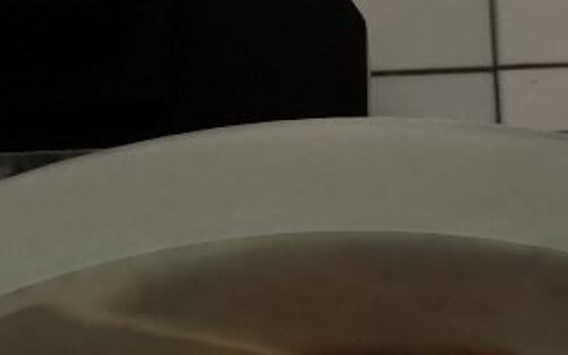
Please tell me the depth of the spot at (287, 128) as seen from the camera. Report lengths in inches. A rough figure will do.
In this image, the depth of the spot at (287, 128) is roughly 4 inches.
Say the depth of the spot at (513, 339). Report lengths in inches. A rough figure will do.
The range from the camera to the spot at (513, 339) is 5 inches.
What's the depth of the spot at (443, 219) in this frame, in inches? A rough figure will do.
By my estimate, the spot at (443, 219) is 4 inches from the camera.
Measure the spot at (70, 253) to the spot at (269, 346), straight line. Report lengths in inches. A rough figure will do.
In the real scene, the spot at (70, 253) and the spot at (269, 346) are separated by 2 inches, point to point.
